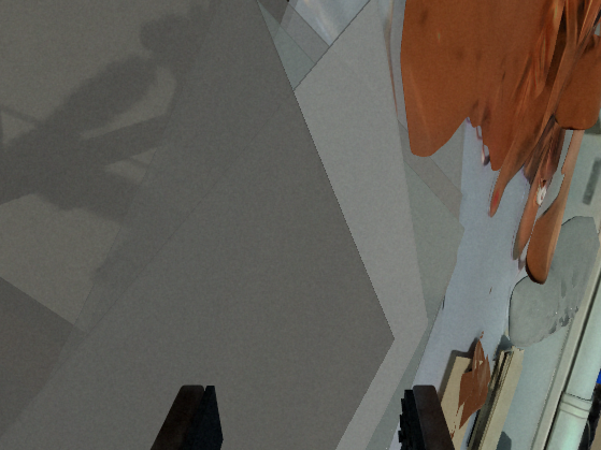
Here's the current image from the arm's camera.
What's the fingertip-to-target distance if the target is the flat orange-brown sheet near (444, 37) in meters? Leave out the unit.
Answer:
0.211
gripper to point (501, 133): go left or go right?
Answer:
right
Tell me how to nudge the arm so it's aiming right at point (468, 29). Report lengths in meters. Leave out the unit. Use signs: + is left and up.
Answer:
(-0.086, 0.098)
